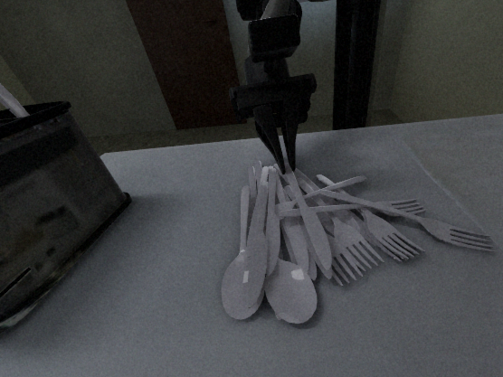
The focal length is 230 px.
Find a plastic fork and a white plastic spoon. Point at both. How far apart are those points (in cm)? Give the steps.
Plastic fork: pixel (438, 230), depth ≈ 20.6 cm
White plastic spoon: pixel (283, 290), depth ≈ 18.0 cm
Difference in the image plane ≈ 14.8 cm
Depth difference = 20.6 - 18.0 = 2.6 cm
Total distance = √(difference in the image plane² + depth difference²) = √(14.8² + 2.6²) = 15.0 cm
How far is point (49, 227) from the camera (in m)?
0.216
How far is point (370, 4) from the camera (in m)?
0.509
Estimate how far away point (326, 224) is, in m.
0.233
